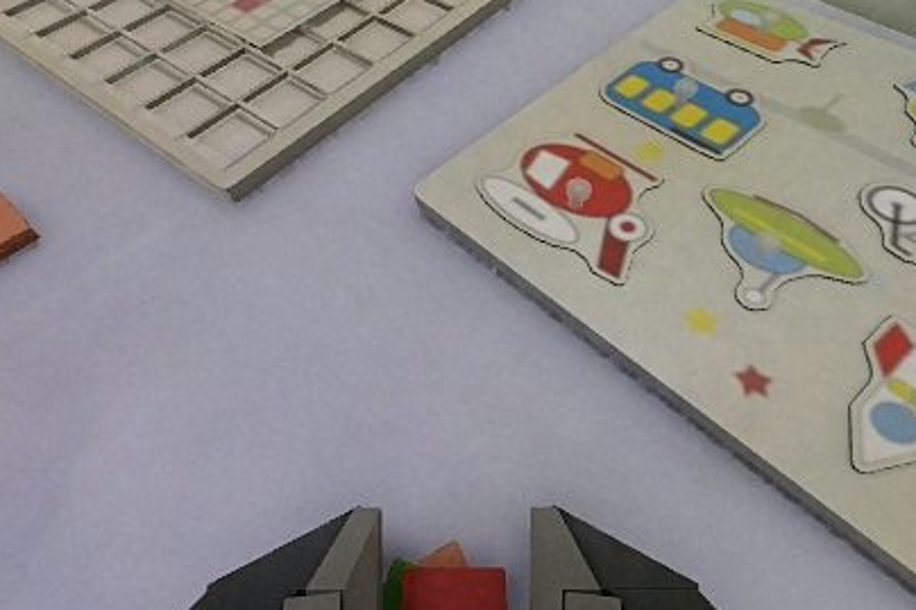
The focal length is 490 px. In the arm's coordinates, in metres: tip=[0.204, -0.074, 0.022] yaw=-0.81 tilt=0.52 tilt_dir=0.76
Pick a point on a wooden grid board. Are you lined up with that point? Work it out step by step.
Wooden grid board: at (141, 57)
Where the gripper would land: (456, 568)
Error right in the picture ≈ -0.144 m
Error up in the picture ≈ 0.213 m
Picture right, in the arm's axes = (cos(yaw), sin(yaw)) = (cos(-0.81), sin(-0.81)) = (0.689, -0.724)
Picture up, in the arm's axes = (-sin(yaw), cos(yaw)) = (0.724, 0.689)
Move = error right × picture right + error up × picture up = -0.144 × (0.689, -0.724) + 0.213 × (0.724, 0.689) = (0.055, 0.251) m
Goal = tip + move = (0.204, -0.074) + (0.055, 0.251) = (0.259, 0.177) m
Length of the move = √(0.055² + 0.251²) = 0.257 m
Lined up (within 0.02 m)? 0.257 ≥ 0.02, so no
